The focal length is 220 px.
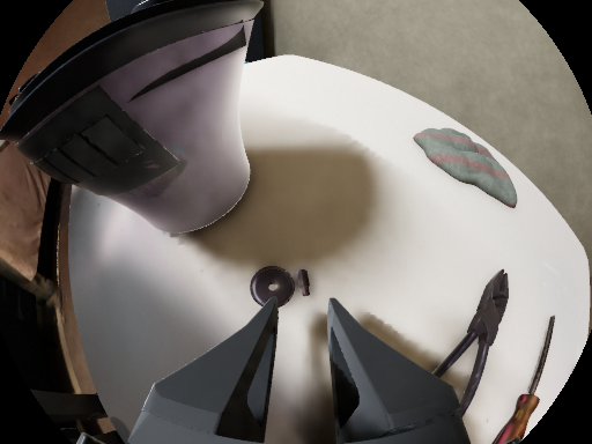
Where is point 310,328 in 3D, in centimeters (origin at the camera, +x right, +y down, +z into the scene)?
(0.9, 6.9, 12.8)

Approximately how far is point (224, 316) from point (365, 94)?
1.282 ft

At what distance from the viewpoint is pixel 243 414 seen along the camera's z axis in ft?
0.13

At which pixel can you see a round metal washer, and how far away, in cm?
(256,290), 14.1 cm

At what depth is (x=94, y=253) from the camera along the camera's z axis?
0.506ft

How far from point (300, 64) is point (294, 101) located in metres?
0.24

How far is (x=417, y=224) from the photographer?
17.2 cm

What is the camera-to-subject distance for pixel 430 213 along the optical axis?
0.18 m

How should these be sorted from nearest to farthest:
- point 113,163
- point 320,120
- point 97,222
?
point 113,163 < point 97,222 < point 320,120

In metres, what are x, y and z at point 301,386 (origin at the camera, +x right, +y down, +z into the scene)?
(0.003, 0.101, 0.106)

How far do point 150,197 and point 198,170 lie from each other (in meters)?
0.03

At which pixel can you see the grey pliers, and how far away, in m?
(487, 337), 0.101 m

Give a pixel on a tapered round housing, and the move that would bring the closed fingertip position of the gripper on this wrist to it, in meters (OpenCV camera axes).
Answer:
(171,137), offset (-0.057, -0.080, -0.027)

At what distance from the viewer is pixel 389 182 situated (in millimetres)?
200

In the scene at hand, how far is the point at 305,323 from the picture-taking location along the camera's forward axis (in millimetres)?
130

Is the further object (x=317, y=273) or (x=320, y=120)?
(x=320, y=120)

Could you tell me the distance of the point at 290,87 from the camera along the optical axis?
337 mm

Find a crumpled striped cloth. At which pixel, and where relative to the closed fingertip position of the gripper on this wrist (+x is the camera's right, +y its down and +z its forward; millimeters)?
(445, 155), offset (172, -121, 99)

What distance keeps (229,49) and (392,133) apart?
9.65 inches

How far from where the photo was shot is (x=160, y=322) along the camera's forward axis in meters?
0.13
